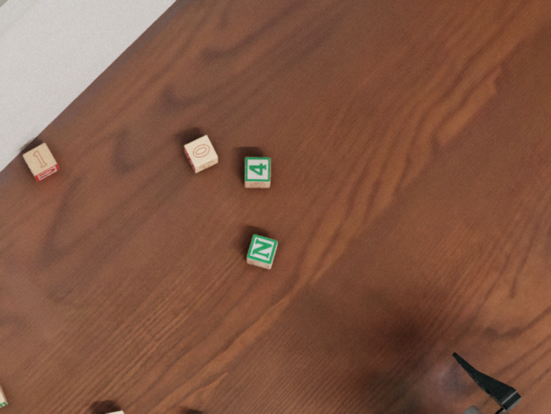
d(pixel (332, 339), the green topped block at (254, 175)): 0.21 m
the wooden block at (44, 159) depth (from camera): 1.89 m
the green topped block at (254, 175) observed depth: 1.90 m
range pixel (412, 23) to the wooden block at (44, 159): 0.47 m
